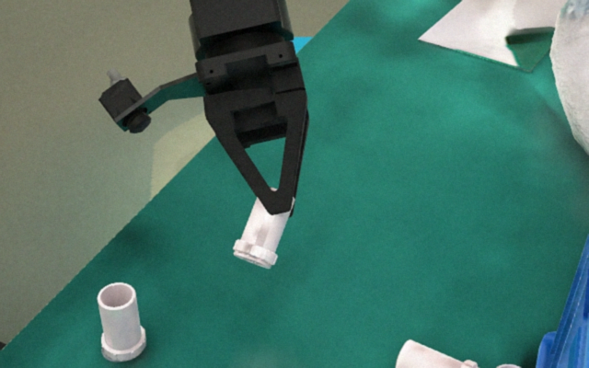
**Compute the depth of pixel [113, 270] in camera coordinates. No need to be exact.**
About 0.61 m.

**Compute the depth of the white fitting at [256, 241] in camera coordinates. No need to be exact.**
About 0.52 m.

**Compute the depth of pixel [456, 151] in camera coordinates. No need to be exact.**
About 0.74 m.

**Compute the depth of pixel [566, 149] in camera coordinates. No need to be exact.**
About 0.75 m.

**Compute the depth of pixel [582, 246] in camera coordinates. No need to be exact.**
About 0.64 m.

